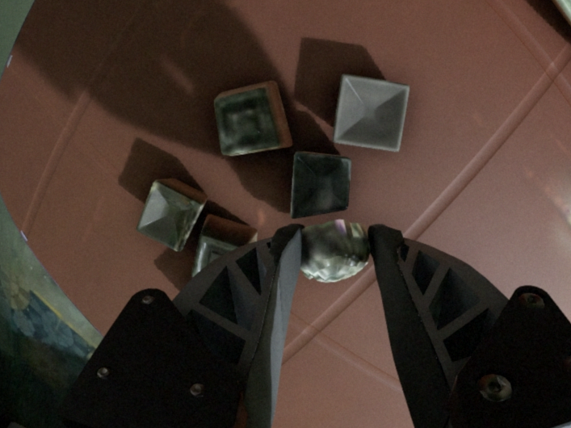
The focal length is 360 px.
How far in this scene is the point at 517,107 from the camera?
0.395 feet

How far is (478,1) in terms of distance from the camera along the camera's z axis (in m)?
0.108

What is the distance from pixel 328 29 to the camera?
120mm

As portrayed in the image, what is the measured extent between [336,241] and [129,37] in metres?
0.116

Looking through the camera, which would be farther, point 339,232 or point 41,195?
point 41,195

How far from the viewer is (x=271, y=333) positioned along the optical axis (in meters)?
0.073

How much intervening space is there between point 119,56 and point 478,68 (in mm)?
148

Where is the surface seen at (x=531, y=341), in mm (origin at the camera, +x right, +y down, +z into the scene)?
(37, 21, 44)

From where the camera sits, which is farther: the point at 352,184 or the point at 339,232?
the point at 352,184

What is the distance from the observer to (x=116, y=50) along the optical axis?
0.131 m

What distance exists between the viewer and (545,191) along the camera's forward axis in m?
0.130

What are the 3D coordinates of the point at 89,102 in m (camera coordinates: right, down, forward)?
(-0.089, -0.046, 0.139)

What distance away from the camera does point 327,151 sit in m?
0.135

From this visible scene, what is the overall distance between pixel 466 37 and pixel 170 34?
0.386ft

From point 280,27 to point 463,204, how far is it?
4.02 inches

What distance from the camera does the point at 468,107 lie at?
0.403 feet

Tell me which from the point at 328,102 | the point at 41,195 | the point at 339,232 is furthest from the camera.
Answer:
the point at 41,195

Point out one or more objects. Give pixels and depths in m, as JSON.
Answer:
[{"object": "molded sweet", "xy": [371, 126], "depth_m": 0.119}, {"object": "square sweet", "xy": [324, 182], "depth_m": 0.127}]
